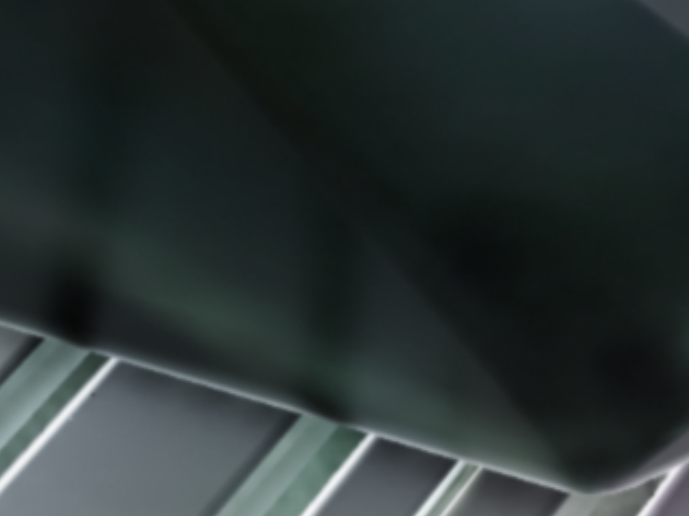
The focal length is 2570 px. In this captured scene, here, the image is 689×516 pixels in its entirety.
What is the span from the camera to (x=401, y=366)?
26.0cm

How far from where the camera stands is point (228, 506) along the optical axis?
10.80 inches

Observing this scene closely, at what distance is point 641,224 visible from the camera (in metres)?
0.250

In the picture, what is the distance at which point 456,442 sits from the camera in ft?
0.876

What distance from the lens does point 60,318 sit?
27.5 centimetres

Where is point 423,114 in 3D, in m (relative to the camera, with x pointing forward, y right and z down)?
(0.239, 0.007, -0.013)

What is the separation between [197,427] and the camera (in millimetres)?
280

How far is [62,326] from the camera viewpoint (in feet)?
0.907

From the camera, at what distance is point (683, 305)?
25.5cm

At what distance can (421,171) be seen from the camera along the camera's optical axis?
0.242 m

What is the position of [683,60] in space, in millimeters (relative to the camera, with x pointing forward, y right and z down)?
(243, 32, -19)
